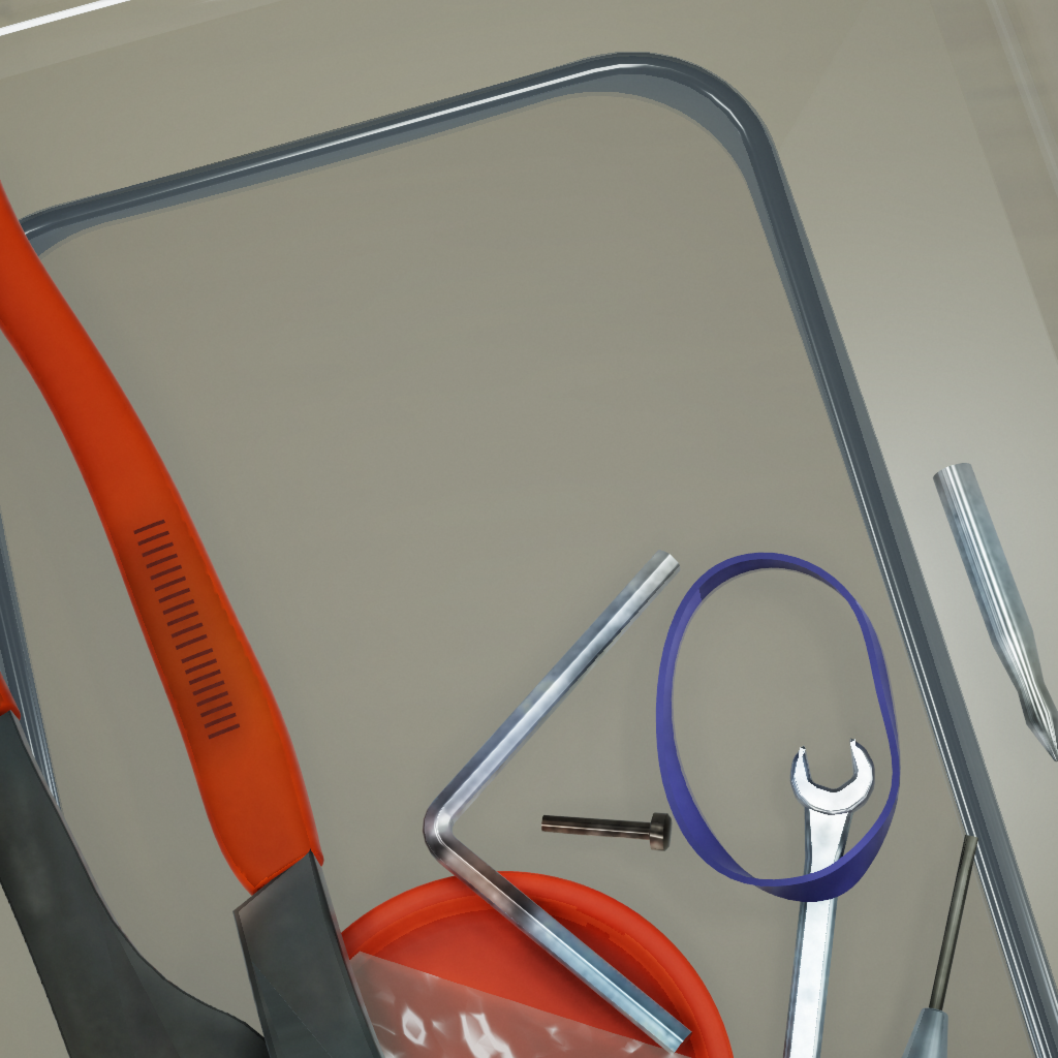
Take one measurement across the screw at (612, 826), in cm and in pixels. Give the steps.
True span ≈ 1.8 cm
Opposite edges: (542, 818), (671, 833)
Apparent span = √((671 − 542)² + (833 − 818)²) = 130 px
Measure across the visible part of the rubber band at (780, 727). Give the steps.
True span ≈ 3.3 cm
Opposite edges: (656, 727), (896, 727)
Apparent span = 896 − 656 = 240 px
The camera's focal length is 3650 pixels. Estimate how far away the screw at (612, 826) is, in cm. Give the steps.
Depth = focal length × true span / apparent span = 3650 × 1.8 / 130 = 50.5 cm
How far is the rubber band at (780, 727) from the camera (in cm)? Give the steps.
Depth = focal length × true span / apparent span = 3650 × 3.3 / 240 = 50.2 cm
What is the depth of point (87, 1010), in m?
0.495
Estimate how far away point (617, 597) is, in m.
0.517
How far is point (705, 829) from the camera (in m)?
0.507
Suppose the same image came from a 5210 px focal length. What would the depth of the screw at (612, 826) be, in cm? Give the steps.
Depth = focal length × true span / apparent span = 5210 × 1.8 / 130 = 72.1 cm
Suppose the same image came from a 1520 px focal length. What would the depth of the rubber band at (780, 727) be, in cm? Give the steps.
Depth = focal length × true span / apparent span = 1520 × 3.3 / 240 = 20.9 cm
